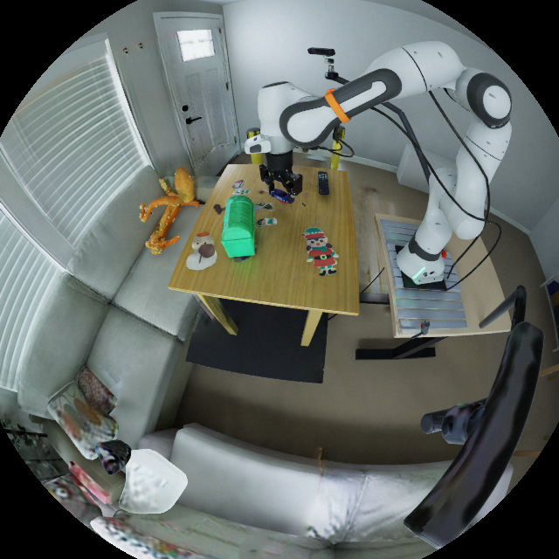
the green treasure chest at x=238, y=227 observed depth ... 0.480 m
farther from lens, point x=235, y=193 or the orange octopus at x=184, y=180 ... the orange octopus at x=184, y=180
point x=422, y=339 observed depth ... 0.934 m
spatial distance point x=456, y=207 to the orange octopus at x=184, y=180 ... 1.552 m
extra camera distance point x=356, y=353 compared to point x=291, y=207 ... 0.634 m
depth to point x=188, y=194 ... 1.398 m
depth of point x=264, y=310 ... 1.047 m
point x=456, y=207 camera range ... 0.398 m
